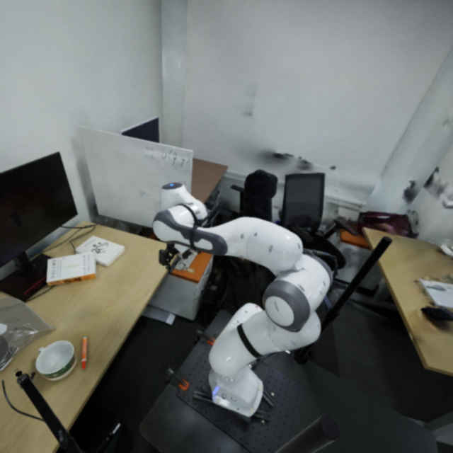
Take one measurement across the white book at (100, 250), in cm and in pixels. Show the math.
True span ~ 23.8 cm
Opposite edges: (82, 243), (118, 257)
Apparent span = sqrt((118 - 82)**2 + (257 - 243)**2) = 39 px
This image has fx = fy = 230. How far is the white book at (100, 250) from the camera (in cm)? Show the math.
Distance = focal length * true span / apparent span = 230 * 23.8 / 39 = 140.4 cm
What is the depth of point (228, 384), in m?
0.846
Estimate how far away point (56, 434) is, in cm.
57.7
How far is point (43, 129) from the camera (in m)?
1.276
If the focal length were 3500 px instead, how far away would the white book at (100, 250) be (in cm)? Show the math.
Distance = focal length * true span / apparent span = 3500 * 23.8 / 39 = 2135.9 cm
